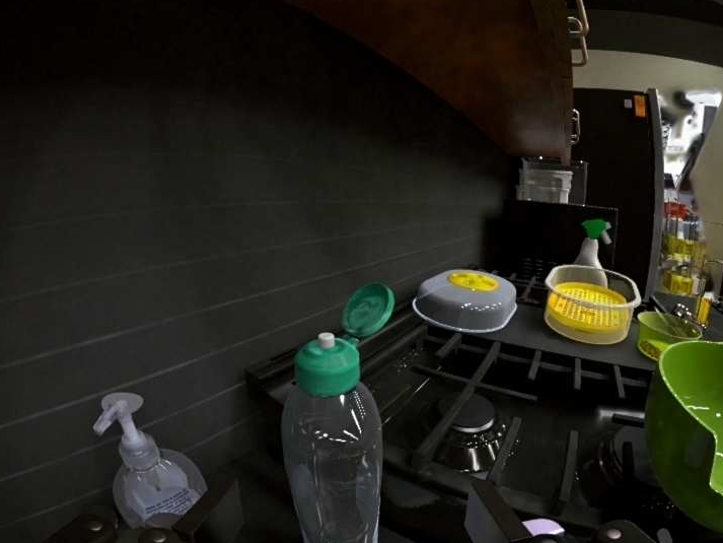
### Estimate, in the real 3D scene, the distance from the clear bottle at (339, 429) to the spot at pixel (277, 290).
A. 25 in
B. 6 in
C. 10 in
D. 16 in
C. 10 in

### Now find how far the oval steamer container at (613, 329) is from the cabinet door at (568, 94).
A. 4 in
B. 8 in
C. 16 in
C. 16 in

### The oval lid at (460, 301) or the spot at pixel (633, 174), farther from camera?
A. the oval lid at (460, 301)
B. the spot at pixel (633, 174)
B. the spot at pixel (633, 174)

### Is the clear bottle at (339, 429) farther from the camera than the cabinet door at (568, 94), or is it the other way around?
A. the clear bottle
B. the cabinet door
B. the cabinet door

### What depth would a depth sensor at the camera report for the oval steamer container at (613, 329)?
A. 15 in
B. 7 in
A. 15 in

